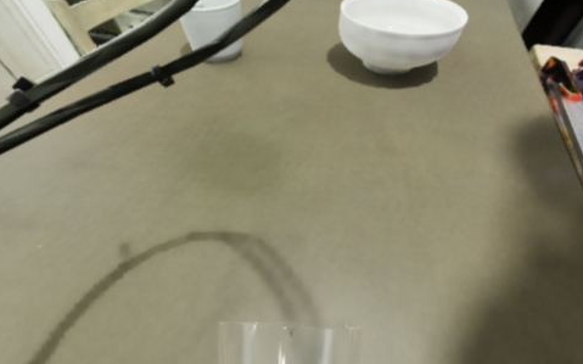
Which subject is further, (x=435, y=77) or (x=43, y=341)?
(x=435, y=77)

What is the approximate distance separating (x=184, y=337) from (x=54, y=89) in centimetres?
15.2

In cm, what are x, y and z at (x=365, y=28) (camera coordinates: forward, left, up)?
(31.8, -9.0, 18.2)

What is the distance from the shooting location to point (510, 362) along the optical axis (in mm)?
150

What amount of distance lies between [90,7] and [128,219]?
2.070 ft

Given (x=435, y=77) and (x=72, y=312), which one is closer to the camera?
(x=72, y=312)

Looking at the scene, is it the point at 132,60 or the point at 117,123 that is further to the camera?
the point at 132,60

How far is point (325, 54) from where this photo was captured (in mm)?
427

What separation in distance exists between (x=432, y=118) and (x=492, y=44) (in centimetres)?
26.9

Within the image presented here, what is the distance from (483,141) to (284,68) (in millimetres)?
281

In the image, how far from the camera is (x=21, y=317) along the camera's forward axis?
6.75 inches

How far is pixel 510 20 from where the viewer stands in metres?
0.519

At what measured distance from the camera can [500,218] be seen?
0.219 m

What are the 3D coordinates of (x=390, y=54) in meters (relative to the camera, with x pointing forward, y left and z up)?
(0.321, -0.122, 0.154)

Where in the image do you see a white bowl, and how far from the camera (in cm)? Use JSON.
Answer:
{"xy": [386, 43], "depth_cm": 31.4}

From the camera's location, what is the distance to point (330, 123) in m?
0.309

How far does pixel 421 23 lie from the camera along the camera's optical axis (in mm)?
408

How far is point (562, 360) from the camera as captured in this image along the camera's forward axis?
5.91 inches
